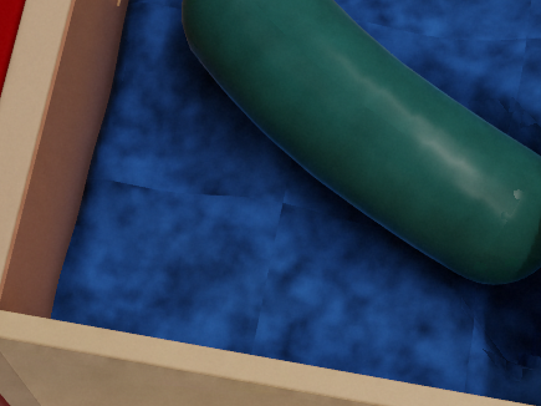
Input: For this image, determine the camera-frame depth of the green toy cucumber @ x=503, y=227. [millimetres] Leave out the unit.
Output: 245
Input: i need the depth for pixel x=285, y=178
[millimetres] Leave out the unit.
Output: 267
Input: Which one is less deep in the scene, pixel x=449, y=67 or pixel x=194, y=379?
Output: pixel x=194, y=379
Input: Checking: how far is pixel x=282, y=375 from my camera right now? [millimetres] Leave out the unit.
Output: 222
